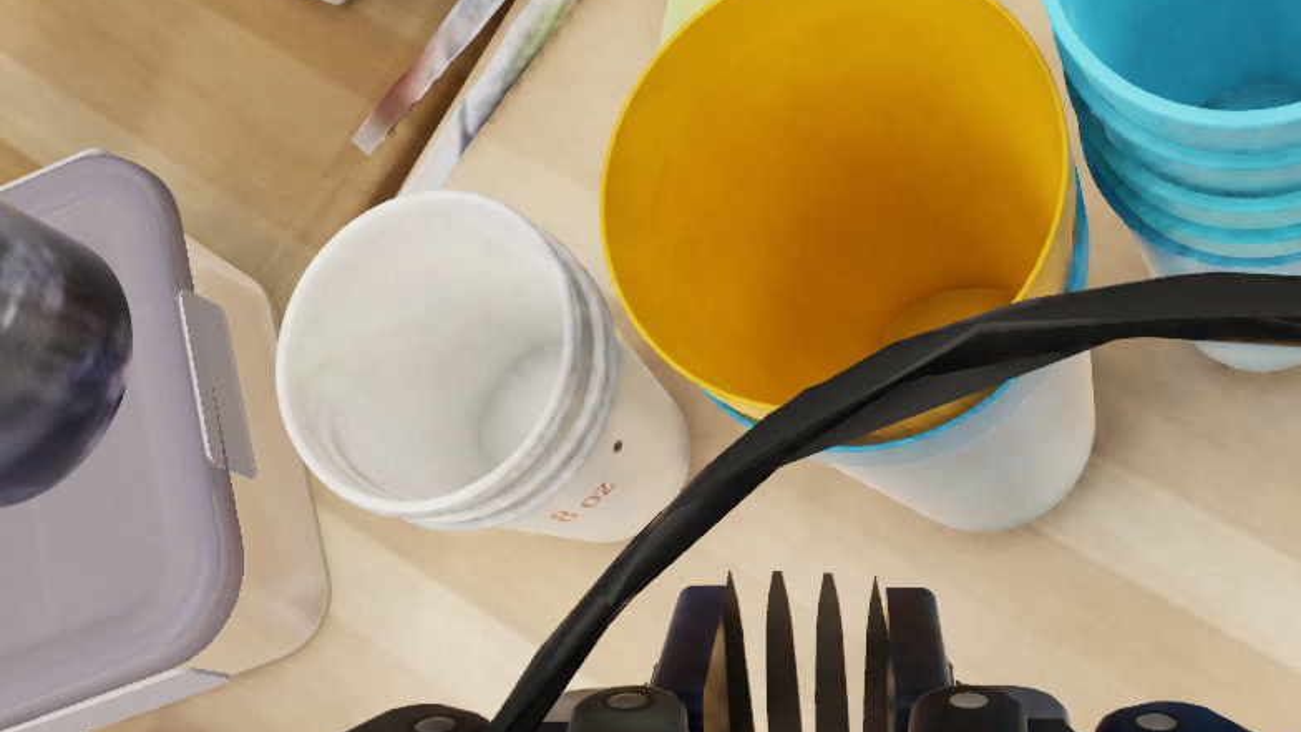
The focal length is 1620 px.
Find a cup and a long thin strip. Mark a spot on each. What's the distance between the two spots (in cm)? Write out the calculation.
Cup: at (482, 346), depth ≈ 45.9 cm
Long thin strip: at (445, 42), depth ≈ 54.4 cm
Gap across the image ≈ 11.5 cm
Depth gap = 54.4 − 45.9 = 8.5 cm
Total distance = √(gap across the image² + depth gap²) = √(11.5² + 8.5²) = 14.3 cm
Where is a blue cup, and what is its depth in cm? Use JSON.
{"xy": [1187, 203], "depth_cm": 31.1}
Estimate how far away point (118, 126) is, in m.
0.573
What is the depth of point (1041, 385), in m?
0.338
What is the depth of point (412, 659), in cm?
50.1
